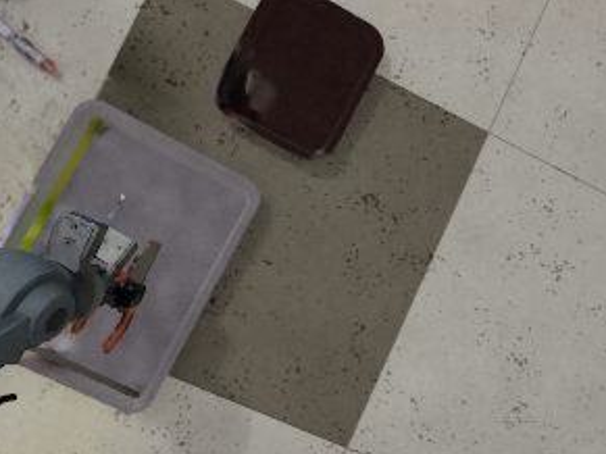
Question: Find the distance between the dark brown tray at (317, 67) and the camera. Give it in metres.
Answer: 0.86

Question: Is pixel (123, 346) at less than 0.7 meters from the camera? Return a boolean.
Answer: False

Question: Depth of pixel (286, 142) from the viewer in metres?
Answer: 0.83

